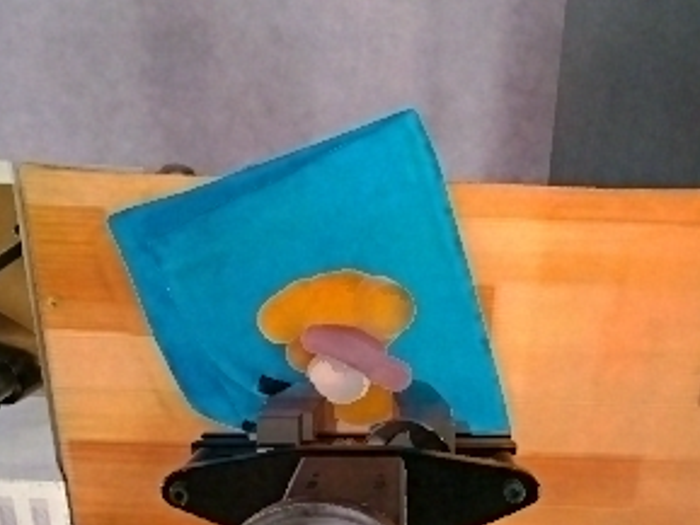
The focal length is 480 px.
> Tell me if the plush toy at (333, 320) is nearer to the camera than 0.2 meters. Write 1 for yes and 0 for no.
1
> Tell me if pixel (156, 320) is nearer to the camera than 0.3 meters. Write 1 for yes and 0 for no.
1
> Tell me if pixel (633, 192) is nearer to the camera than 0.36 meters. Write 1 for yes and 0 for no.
1
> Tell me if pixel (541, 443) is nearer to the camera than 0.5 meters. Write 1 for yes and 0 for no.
1
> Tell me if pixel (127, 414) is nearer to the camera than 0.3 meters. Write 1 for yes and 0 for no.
1
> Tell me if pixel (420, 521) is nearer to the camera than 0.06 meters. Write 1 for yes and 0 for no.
0
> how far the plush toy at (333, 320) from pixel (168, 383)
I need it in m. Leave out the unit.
0.127
